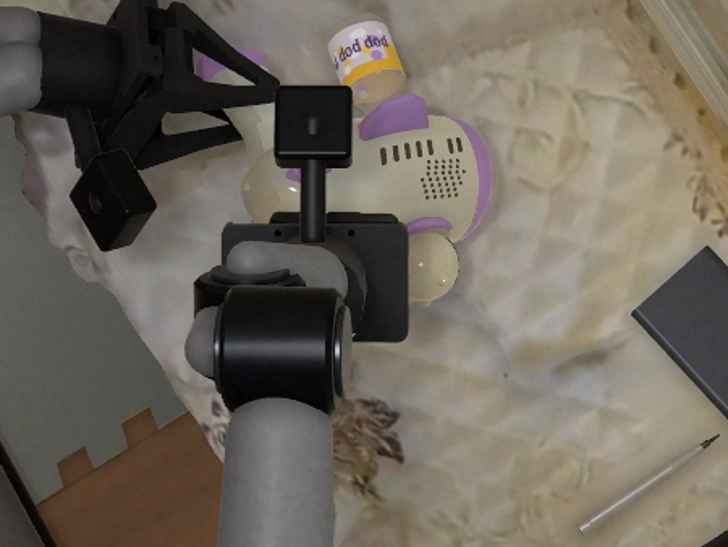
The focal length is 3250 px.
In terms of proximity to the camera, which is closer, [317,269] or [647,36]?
[317,269]

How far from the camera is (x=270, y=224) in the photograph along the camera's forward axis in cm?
177.5

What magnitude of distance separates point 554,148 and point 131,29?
0.29 m

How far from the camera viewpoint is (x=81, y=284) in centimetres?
263.1

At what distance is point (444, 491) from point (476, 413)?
50 millimetres

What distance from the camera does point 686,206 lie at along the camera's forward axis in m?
1.96

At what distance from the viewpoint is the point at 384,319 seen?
1.78m

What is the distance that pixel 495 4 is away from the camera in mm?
1982

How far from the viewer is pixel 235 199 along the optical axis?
1.96 meters

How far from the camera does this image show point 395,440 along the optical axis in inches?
75.85

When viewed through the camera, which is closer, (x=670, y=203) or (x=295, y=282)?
(x=295, y=282)

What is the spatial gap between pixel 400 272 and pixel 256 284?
0.455ft

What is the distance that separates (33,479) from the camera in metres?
2.60

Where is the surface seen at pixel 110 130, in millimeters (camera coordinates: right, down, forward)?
(-143, -81, 1845)

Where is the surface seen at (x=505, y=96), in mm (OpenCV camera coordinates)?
(86, -107, 1970)

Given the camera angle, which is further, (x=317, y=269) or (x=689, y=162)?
(x=689, y=162)

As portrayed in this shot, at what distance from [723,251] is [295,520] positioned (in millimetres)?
460
